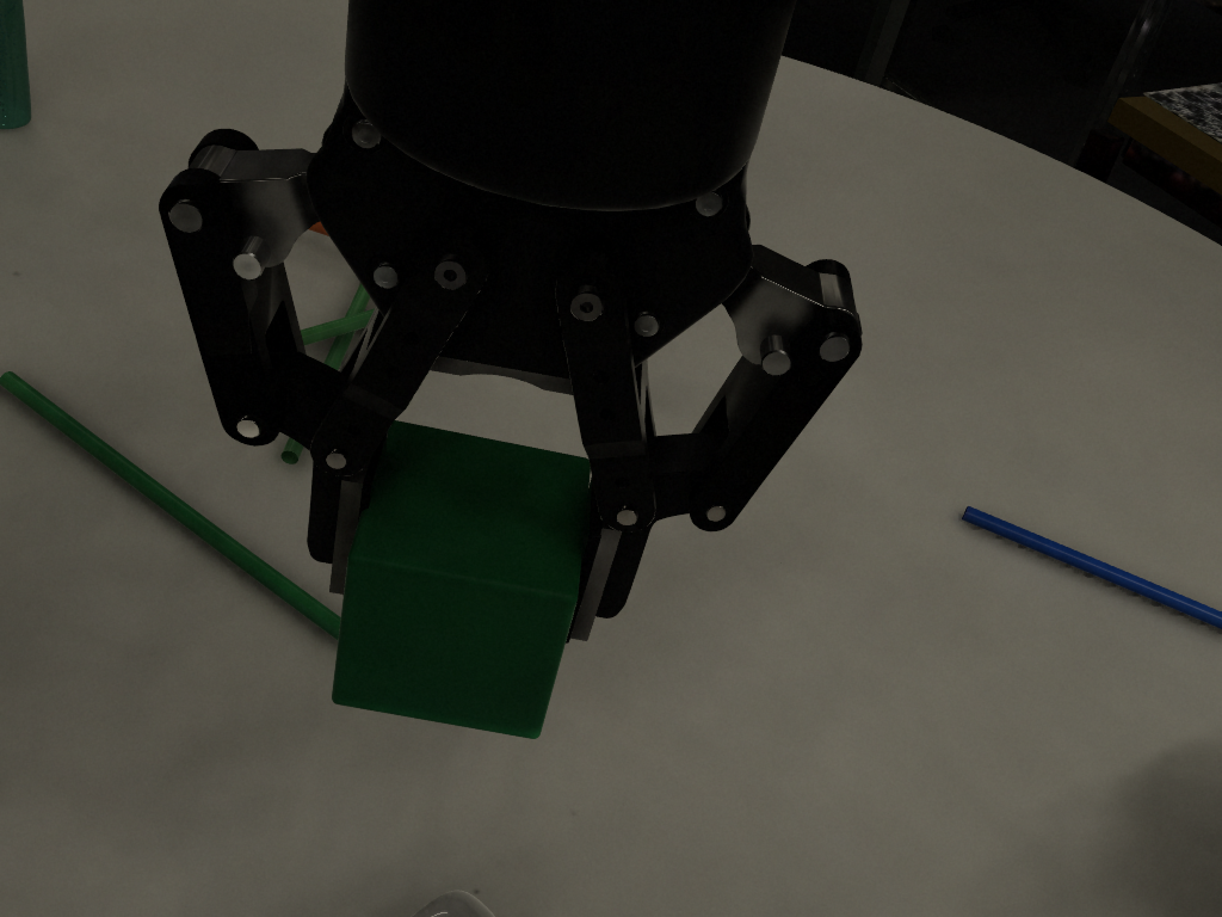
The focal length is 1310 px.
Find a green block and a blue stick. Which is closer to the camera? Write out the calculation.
Green block: at (431, 594), depth ≈ 28.2 cm
Blue stick: at (1050, 547), depth ≈ 63.2 cm
Depths: 28.2 < 63.2
Answer: green block
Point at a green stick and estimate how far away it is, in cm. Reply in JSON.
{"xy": [203, 527], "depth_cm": 52.3}
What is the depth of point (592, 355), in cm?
25.2
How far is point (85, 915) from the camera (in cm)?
39.9
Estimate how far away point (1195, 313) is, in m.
0.876
